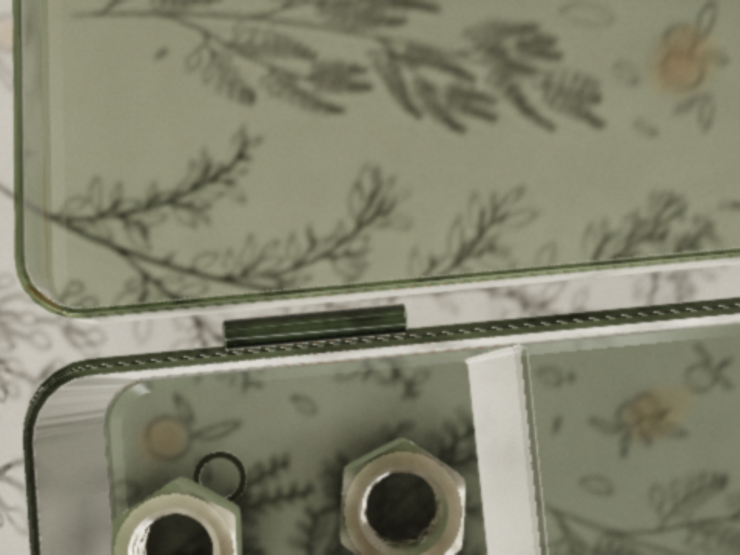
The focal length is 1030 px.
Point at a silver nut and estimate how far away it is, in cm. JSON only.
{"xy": [450, 484], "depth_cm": 19.1}
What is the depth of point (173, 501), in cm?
18.9
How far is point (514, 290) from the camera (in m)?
0.211
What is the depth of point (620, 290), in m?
0.211
